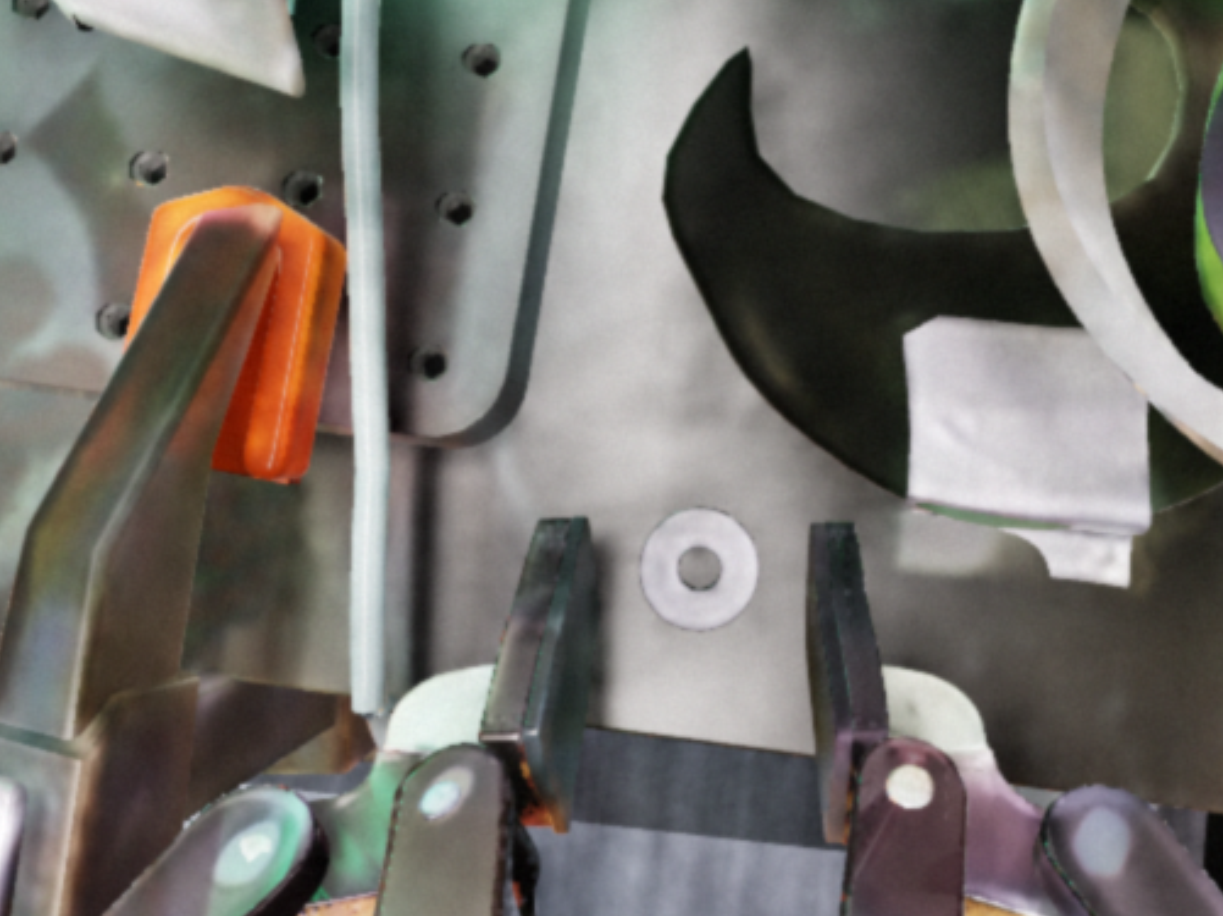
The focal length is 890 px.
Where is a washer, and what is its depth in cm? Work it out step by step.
Position in the image: (738, 572)
Opposite edges: (699, 505), (699, 632)
Size in the image = 632 - 505 = 127 px
Physical size ≈ 2.0 cm
Distance from the camera = focal length · physical size / size in the image = 890 · 2.0 / 127 = 14.0 cm
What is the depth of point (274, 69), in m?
0.113
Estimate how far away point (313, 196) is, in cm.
15.2
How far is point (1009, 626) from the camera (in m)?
0.149
